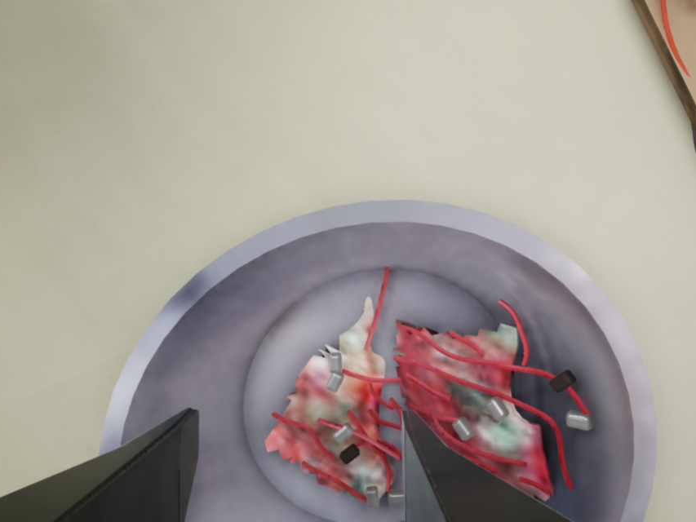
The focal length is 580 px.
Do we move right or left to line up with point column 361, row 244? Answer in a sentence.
The side of the gripper that point column 361, row 244 is on is the right.
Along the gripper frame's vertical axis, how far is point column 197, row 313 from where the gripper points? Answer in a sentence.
The up/down move of the end effector in its own frame that lines it up with point column 197, row 313 is 3.5 cm up.
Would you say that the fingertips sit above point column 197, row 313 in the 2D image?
No.
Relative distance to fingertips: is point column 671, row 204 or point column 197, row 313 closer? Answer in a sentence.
When point column 671, row 204 and point column 197, row 313 are compared by distance to the fingertips, the closer is point column 197, row 313.
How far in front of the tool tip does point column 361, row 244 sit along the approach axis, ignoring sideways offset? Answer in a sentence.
For the fingertips to be even with point column 361, row 244, the arm must advance 1.4 cm.
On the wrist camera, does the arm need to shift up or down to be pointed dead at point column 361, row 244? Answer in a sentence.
In the camera picture, the jaws need to travel toward point column 361, row 244 by going up.
